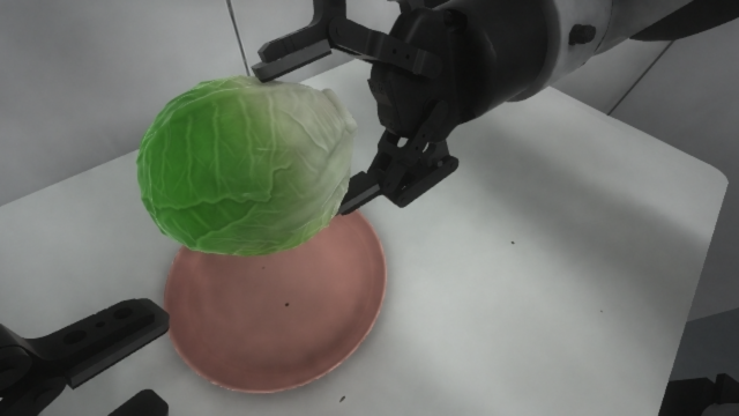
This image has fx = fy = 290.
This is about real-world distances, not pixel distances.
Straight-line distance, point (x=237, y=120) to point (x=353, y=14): 503 millimeters.
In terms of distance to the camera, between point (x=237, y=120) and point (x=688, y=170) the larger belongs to point (x=688, y=170).
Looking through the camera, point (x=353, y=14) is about 512 millimeters away.
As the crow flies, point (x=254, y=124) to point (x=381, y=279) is 204 millimeters.
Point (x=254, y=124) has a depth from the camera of 116 millimeters.
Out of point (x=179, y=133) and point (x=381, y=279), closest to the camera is point (x=179, y=133).
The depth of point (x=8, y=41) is 259 millimeters.
